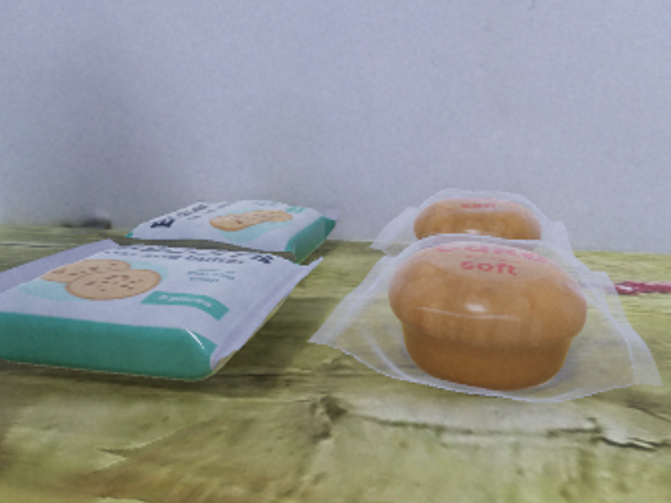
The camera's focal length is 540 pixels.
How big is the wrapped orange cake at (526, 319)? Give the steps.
Real span ≈ 9.2 cm
Edges: (347, 295), (639, 335)
Span in the image = √((639 - 347)² + (335 - 295)²) = 295 px
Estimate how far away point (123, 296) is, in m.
0.167
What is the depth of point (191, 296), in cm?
16.8
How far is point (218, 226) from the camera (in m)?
0.257
